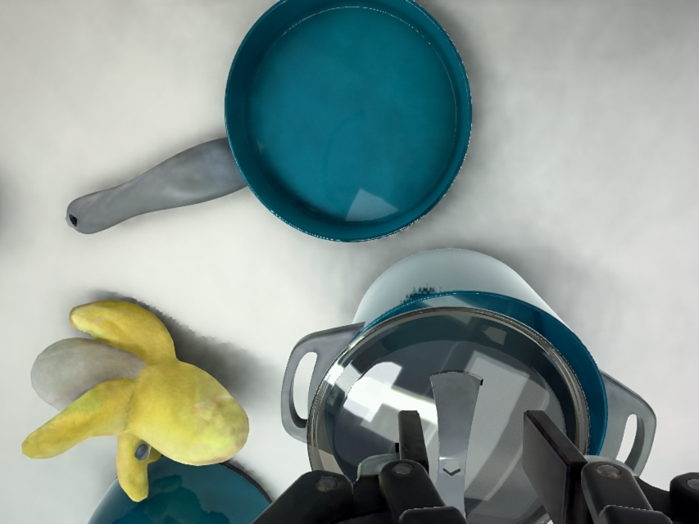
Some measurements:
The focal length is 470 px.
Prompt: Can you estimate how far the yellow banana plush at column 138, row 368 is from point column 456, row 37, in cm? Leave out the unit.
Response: 23.3

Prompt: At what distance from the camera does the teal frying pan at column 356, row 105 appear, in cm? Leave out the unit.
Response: 23.3

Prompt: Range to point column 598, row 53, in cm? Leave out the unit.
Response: 21.6

